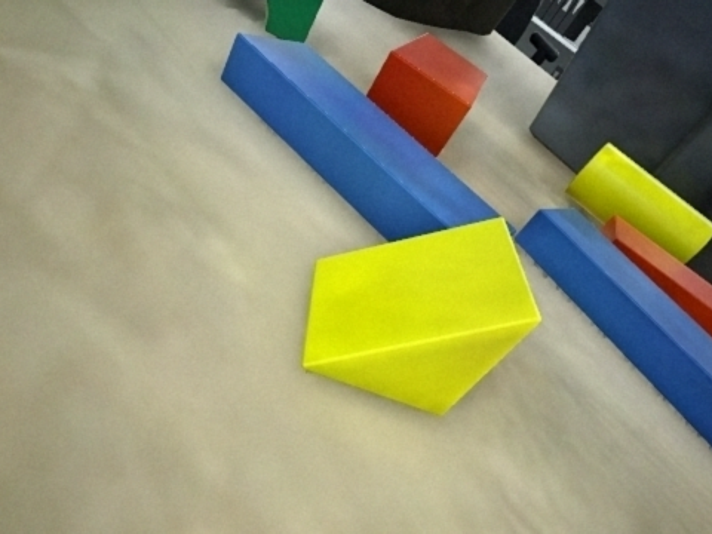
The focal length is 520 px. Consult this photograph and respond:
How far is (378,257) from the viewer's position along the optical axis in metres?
0.10

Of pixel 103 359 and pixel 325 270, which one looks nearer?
pixel 103 359

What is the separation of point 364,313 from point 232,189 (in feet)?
0.15

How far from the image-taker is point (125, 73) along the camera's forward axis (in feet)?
0.43

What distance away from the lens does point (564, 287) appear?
0.539ft

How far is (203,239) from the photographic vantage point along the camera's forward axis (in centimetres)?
10.1

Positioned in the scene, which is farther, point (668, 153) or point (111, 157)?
point (668, 153)

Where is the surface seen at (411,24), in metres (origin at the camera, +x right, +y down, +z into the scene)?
(0.039, -0.169, 0.361)

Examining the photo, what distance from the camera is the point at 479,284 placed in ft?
0.30

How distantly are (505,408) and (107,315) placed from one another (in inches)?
3.08

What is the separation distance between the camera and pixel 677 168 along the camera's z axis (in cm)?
24.1

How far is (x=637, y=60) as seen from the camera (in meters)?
0.25

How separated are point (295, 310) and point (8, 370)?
0.05m

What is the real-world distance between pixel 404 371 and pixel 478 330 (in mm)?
15

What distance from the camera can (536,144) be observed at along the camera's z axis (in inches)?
11.51

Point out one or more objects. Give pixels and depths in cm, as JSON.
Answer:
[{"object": "yellow block", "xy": [429, 334], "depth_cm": 8.5}, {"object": "blue plank block", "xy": [623, 294], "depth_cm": 15.2}]

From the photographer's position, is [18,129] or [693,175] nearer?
[18,129]

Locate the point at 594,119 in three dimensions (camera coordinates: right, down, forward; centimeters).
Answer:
(12.8, -7.9, 27.3)
